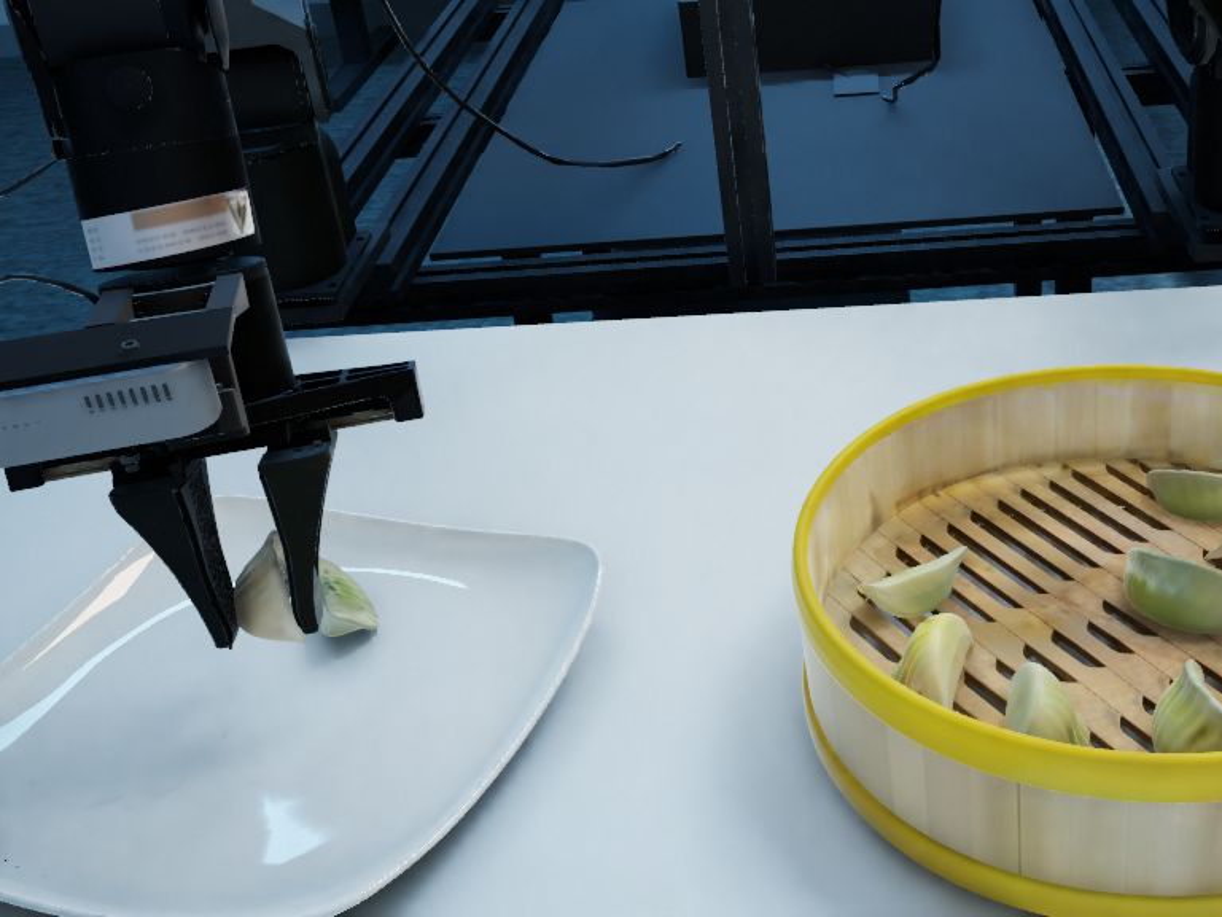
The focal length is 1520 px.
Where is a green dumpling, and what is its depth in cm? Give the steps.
Location: (1154, 585)
Edge pixels: (1183, 630), (1203, 565)
Size in pixels = √((1203 − 1183)² + (630 − 565)²) = 68 px
Actual size ≈ 2.7 cm
Depth = focal length × actual size ÷ size in pixels = 1520 × 2.7 ÷ 68 = 60.4 cm
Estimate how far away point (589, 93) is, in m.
1.36
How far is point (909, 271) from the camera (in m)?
1.04
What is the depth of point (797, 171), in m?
1.16
